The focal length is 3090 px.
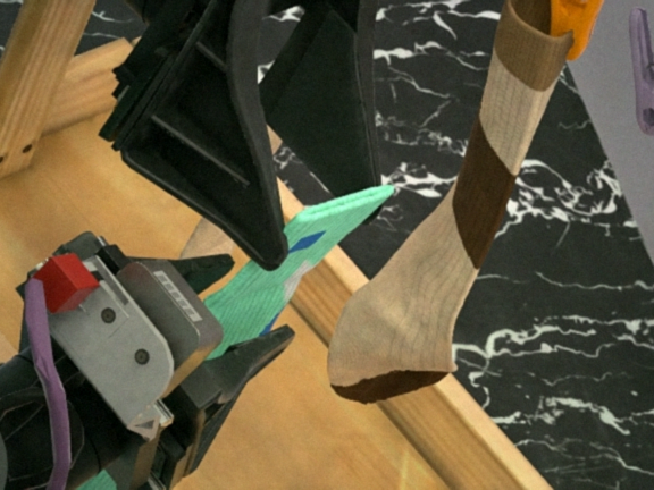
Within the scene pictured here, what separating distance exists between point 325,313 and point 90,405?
590 mm

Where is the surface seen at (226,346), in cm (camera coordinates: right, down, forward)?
(-4.2, 4.3, 130.3)

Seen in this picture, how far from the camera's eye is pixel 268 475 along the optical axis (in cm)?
171.2

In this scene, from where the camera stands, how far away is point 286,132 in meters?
1.313

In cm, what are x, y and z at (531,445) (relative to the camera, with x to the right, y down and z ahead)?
(12.0, 11.7, 180.7)

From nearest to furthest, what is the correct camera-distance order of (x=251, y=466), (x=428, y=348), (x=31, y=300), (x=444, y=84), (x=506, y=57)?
(x=31, y=300) < (x=506, y=57) < (x=428, y=348) < (x=251, y=466) < (x=444, y=84)

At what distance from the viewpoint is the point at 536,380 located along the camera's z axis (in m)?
1.842

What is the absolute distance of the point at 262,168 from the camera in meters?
1.225

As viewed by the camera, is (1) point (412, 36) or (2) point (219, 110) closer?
(2) point (219, 110)

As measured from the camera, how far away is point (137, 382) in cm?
113.4

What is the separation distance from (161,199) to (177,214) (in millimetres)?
14

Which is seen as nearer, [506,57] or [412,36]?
[506,57]

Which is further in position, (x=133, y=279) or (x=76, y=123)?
(x=76, y=123)

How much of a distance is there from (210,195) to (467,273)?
0.855ft

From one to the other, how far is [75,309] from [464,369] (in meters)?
0.709

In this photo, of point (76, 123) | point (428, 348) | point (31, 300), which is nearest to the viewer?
point (31, 300)

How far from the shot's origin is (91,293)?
1.137m

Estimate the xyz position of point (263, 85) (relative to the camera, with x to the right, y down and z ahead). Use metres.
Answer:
(-0.027, -0.068, 1.317)

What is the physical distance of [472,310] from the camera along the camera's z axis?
1.860 meters

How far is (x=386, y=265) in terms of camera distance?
5.093ft

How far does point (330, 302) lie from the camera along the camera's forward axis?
177.9 centimetres

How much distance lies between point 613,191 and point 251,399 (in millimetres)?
343

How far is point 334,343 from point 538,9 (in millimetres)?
226
